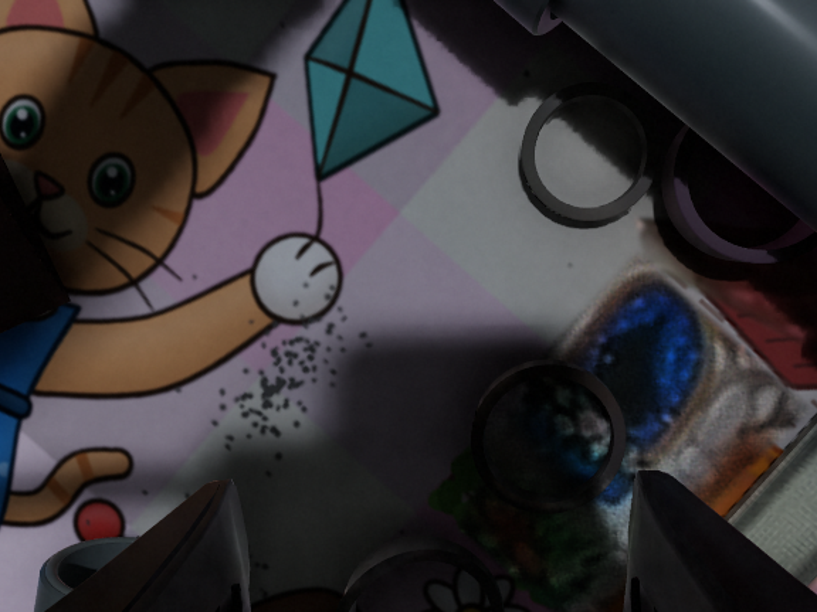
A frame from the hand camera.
How wide does the dark ring at (577,493) measure? Reply in plain English.
A gripper closing on the dark ring at (577,493) needs an opening of about 2.5 cm.

